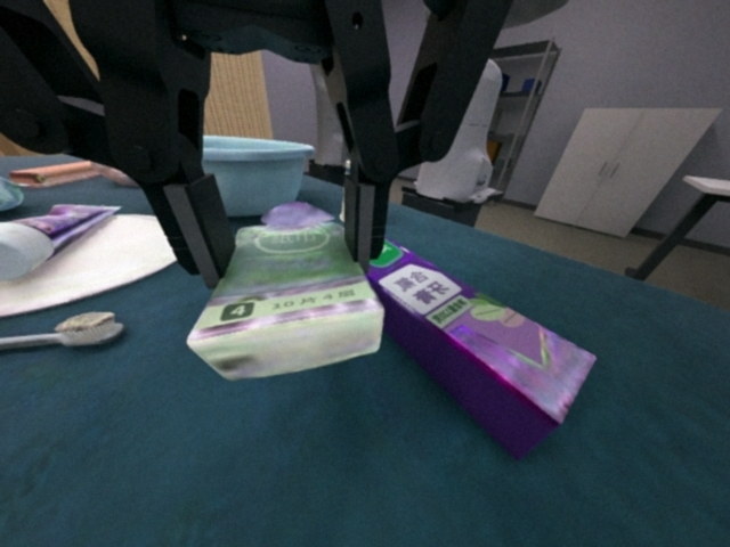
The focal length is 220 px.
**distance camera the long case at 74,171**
45.6 cm

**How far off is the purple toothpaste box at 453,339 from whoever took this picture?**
11.7 cm

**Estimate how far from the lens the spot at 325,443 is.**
10.7 cm

